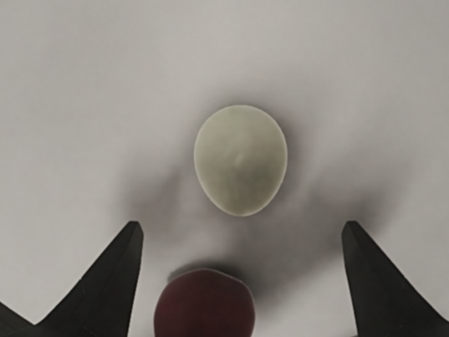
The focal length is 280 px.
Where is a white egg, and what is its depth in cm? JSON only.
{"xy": [231, 155], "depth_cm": 12.1}
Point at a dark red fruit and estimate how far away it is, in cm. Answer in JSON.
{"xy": [205, 334], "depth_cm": 15.2}
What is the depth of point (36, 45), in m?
0.138
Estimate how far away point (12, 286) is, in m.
0.238
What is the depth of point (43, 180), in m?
0.179
